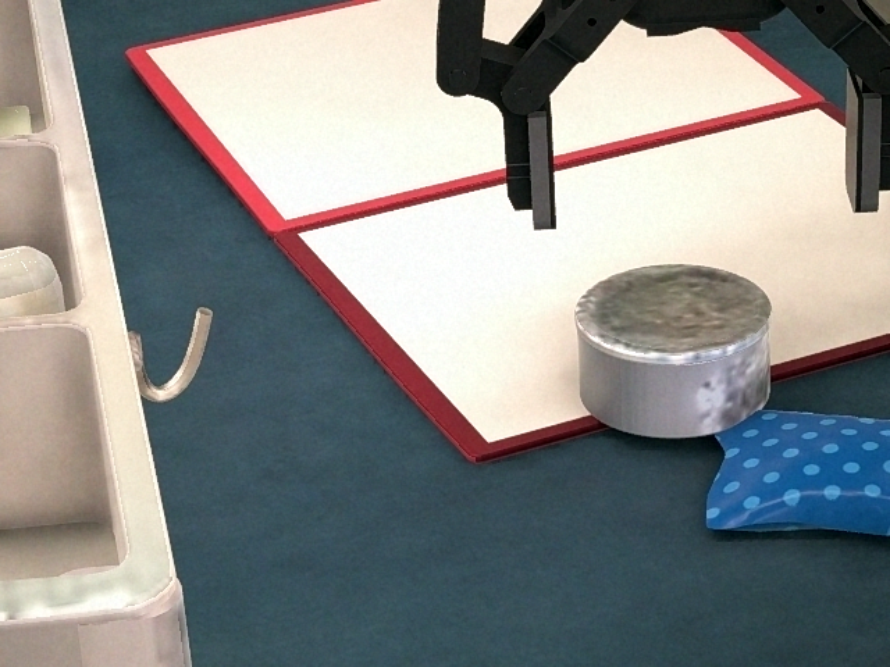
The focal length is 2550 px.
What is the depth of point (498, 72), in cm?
70.9
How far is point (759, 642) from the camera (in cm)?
67.0
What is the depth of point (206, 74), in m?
0.969
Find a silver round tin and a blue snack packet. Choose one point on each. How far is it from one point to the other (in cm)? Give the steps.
Silver round tin: at (637, 405), depth ≈ 74.2 cm
Blue snack packet: at (828, 482), depth ≈ 70.8 cm
Gap across the image ≈ 5.4 cm
Depth gap = 74.2 − 70.8 = 3.4 cm
Total distance = √(gap across the image² + depth gap²) = √(5.4² + 3.4²) = 6.4 cm
